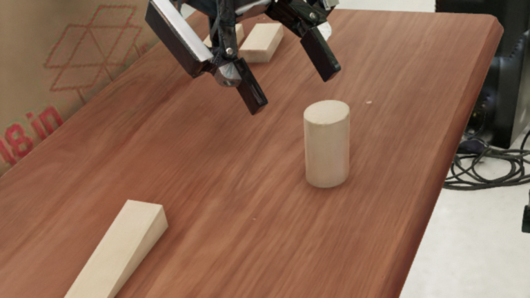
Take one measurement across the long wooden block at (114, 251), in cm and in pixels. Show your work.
Physical span ≈ 3.1 cm
Edge pixels: (100, 242), (137, 267)
Span in pixels = sqrt((137 - 100)^2 + (267 - 242)^2) = 45 px
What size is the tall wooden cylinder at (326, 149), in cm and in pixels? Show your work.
Physical span ≈ 6.3 cm
Edge pixels: (326, 100), (326, 187)
Span in pixels = 187 - 100 = 87 px
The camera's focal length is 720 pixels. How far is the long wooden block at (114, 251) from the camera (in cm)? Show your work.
Distance = focal length * physical span / span in pixels = 720 * 3.1 / 45 = 49.6 cm
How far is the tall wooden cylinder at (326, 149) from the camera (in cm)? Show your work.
Distance = focal length * physical span / span in pixels = 720 * 6.3 / 87 = 52.1 cm
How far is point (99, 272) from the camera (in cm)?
46.5
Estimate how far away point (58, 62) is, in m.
0.692
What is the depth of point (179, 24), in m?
0.491
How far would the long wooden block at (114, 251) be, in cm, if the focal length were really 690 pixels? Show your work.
Distance = focal length * physical span / span in pixels = 690 * 3.1 / 45 = 47.5 cm
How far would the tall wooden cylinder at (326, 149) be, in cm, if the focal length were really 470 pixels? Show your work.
Distance = focal length * physical span / span in pixels = 470 * 6.3 / 87 = 34.0 cm
